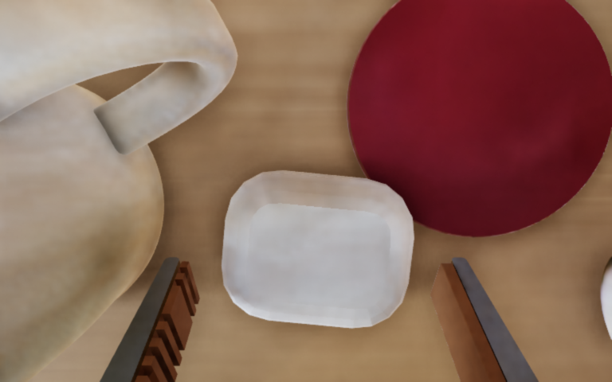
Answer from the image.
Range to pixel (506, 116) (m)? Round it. Maybe 0.11 m.
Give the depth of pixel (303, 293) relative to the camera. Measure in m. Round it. I'd say 0.10 m.
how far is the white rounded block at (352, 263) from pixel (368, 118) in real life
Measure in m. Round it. ~0.05 m
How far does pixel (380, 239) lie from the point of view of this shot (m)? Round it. I'd say 0.10 m.
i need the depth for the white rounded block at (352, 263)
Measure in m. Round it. Roughly 0.10 m.
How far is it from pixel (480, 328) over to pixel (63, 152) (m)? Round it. Estimated: 0.09 m.
